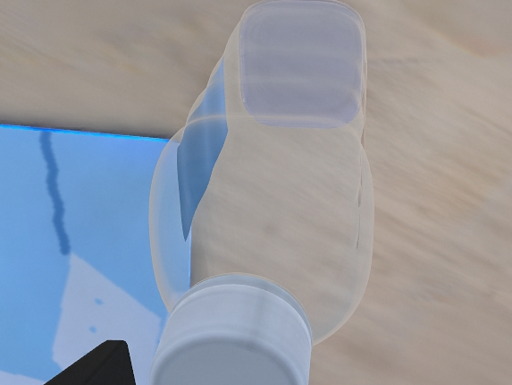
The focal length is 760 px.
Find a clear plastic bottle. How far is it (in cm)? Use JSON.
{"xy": [297, 105], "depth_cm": 21.9}
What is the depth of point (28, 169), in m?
0.37
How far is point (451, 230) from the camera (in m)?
0.38
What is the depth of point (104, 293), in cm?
40.0
